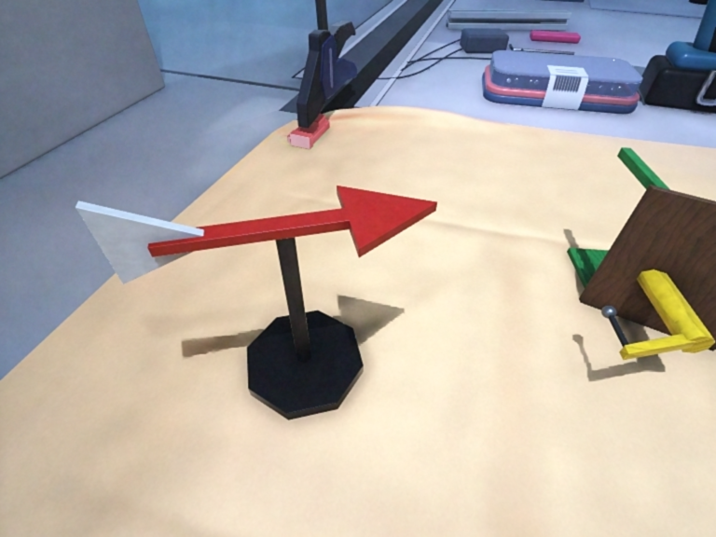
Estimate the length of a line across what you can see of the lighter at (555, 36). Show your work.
Physical size ≈ 8.8 cm
Opposite edges: (529, 35), (580, 38)
Size in pixels = √((580 - 529)² + (38 - 35)²) = 51 px
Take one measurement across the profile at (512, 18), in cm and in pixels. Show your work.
Physical size ≈ 23.6 cm
Opposite edges: (447, 18), (566, 19)
Size in pixels = √((566 - 447)² + (19 - 18)²) = 119 px
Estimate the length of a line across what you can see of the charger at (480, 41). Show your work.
Physical size ≈ 7.9 cm
Opposite edges: (459, 41), (508, 41)
Size in pixels = 508 - 459 = 49 px
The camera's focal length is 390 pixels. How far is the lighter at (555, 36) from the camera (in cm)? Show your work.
Distance from the camera = focal length × physical size / size in pixels = 390 × 8.8 / 51 = 67.3 cm
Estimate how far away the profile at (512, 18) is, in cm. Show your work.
Distance from the camera = focal length × physical size / size in pixels = 390 × 23.6 / 119 = 77.3 cm
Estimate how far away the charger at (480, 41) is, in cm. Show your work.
Distance from the camera = focal length × physical size / size in pixels = 390 × 7.9 / 49 = 62.9 cm
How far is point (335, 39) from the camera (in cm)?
41.1
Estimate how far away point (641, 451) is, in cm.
19.4
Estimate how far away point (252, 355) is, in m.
0.222
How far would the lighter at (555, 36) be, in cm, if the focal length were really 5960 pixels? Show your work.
Distance from the camera = focal length × physical size / size in pixels = 5960 × 8.8 / 51 = 1028.4 cm
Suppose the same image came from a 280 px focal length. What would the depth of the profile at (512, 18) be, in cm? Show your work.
Distance from the camera = focal length × physical size / size in pixels = 280 × 23.6 / 119 = 55.5 cm
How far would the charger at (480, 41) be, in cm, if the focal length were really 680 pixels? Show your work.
Distance from the camera = focal length × physical size / size in pixels = 680 × 7.9 / 49 = 109.6 cm
